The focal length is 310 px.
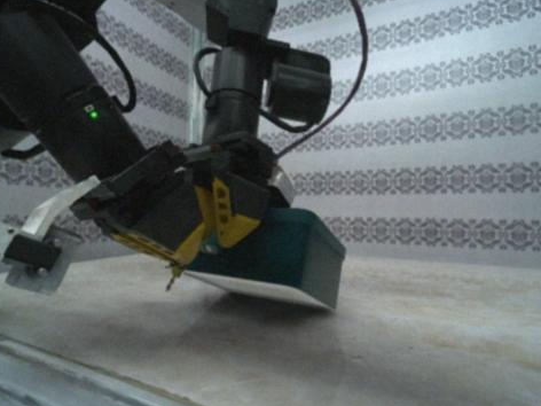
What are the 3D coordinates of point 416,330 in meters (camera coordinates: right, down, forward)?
(0.143, 0.125, 0.308)

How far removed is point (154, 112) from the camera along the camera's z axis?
96.5 centimetres

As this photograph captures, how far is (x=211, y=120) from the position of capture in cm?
30.6

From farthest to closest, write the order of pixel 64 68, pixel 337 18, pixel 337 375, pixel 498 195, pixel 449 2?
pixel 337 18, pixel 449 2, pixel 498 195, pixel 337 375, pixel 64 68

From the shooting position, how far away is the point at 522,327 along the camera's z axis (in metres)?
0.32

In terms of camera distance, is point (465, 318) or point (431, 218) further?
point (431, 218)

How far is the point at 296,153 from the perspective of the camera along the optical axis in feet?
3.17

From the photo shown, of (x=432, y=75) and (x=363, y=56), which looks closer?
(x=363, y=56)

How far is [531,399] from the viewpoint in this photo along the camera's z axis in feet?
0.65

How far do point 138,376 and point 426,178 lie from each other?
793mm

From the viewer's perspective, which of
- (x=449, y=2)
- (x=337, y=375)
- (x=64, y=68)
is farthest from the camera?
(x=449, y=2)

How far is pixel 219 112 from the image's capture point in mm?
304

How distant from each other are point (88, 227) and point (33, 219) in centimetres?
64.8

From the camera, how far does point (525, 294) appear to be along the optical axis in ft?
1.50

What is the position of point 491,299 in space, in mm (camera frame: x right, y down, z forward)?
(296, 130, 424)

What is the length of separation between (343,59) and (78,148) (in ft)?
2.86

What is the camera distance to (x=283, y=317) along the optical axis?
1.124 ft

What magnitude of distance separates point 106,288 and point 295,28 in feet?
2.98

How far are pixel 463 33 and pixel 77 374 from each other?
0.99 metres

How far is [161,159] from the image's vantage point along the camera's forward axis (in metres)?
0.21

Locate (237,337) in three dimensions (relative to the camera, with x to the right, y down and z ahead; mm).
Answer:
(-30, 123, 285)

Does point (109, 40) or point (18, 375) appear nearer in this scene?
point (18, 375)

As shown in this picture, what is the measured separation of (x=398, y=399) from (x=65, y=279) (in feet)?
1.74
